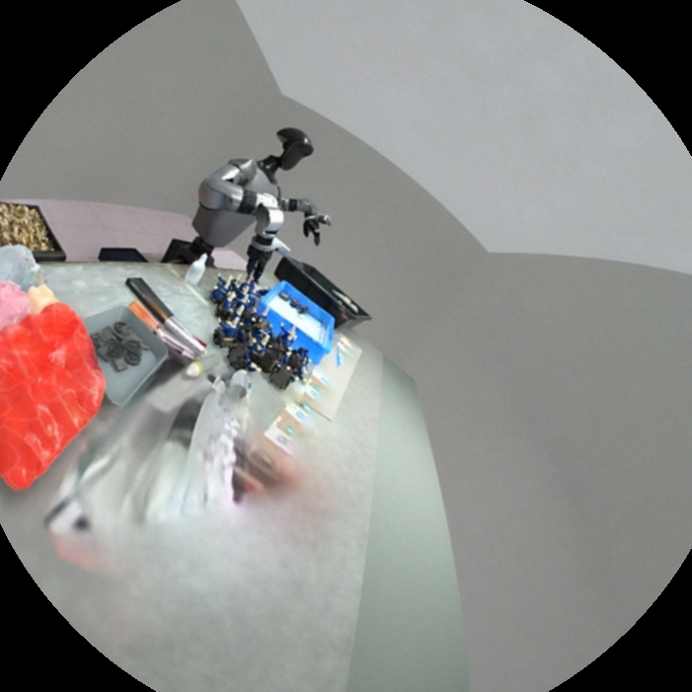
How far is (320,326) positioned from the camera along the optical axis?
3.384ft

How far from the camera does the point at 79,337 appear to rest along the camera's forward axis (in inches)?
7.79

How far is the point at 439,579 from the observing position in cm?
31.8

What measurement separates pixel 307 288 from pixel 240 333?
65.4 cm

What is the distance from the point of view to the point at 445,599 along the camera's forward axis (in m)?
0.280

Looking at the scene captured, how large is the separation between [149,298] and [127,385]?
0.210 meters

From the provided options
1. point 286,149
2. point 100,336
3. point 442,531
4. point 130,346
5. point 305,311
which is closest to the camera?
point 100,336

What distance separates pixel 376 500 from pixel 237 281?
0.603 meters

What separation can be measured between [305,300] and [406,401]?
0.553m

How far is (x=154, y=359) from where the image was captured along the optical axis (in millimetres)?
324

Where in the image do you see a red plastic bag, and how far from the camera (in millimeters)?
(51,360), 152 millimeters

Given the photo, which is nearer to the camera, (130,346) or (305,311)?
(130,346)

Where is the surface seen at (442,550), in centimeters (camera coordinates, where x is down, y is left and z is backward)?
(39.6, -18.6, -39.5)

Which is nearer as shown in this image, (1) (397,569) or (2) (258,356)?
(1) (397,569)

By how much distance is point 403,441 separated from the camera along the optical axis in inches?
27.69

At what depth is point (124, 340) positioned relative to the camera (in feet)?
0.974

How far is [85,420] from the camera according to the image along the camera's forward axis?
165mm

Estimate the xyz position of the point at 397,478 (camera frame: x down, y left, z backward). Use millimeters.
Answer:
(285, -110, -527)
